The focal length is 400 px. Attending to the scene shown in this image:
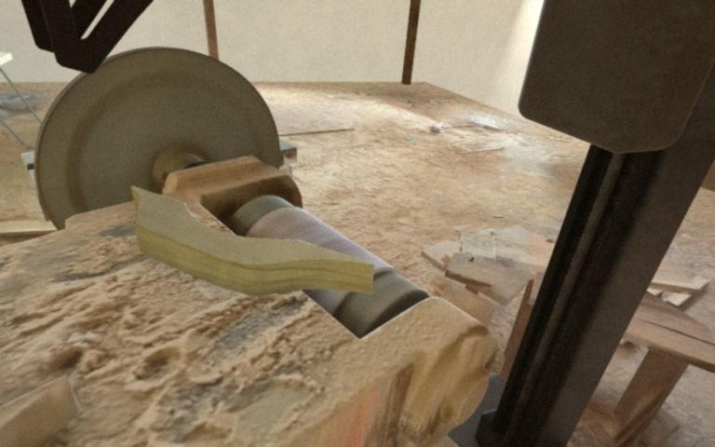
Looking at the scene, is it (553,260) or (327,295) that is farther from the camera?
(553,260)

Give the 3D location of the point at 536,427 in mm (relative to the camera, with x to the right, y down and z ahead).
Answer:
(328, 374, 738)

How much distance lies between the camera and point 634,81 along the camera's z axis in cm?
37.6

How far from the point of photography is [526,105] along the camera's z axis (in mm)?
503

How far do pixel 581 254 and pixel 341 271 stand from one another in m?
0.501

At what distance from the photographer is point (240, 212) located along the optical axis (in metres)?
0.317

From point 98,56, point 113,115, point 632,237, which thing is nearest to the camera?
point 98,56

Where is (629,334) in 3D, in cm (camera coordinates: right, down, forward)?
(68.0, 27.8, 100.6)

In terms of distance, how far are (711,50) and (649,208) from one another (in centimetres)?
20.5

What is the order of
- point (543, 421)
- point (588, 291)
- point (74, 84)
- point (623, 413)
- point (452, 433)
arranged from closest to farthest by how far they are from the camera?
point (74, 84) < point (588, 291) < point (543, 421) < point (452, 433) < point (623, 413)

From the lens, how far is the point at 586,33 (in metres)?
0.415

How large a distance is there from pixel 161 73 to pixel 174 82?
0.016 metres

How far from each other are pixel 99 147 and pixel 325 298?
1.000 ft

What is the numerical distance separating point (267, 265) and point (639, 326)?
3.770ft

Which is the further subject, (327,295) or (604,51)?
(604,51)

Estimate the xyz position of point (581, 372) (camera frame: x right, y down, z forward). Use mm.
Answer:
(373, 247, 671)

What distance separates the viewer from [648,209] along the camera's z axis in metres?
0.515

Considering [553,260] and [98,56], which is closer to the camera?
[98,56]

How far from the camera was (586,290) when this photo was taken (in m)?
0.588

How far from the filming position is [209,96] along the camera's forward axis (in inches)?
17.64

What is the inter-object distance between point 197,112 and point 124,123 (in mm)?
75

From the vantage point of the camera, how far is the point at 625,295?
0.600m

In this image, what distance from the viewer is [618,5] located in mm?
380
